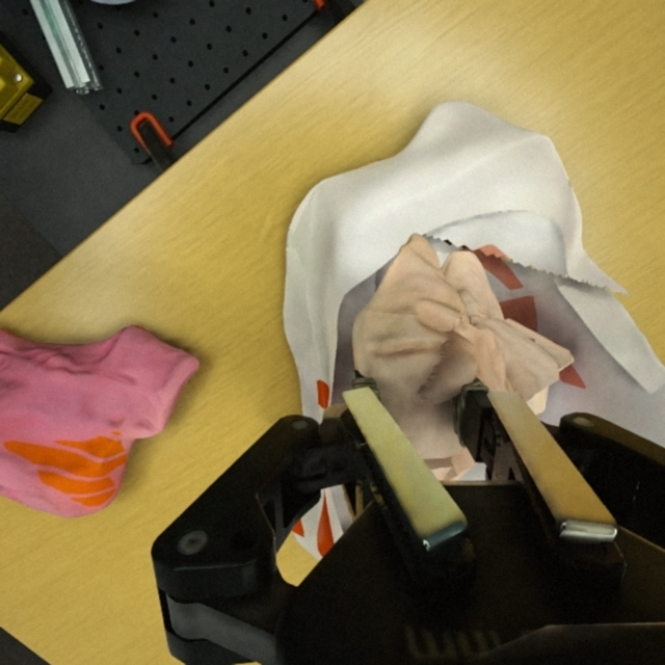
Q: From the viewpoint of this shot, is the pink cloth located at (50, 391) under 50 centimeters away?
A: yes
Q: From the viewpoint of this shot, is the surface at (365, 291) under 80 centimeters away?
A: yes
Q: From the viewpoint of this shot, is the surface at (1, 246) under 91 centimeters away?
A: no
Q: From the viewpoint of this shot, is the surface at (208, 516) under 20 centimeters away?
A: yes
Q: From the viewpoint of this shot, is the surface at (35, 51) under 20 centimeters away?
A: no
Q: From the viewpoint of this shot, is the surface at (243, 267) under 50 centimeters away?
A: yes
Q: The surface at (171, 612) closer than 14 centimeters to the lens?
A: yes
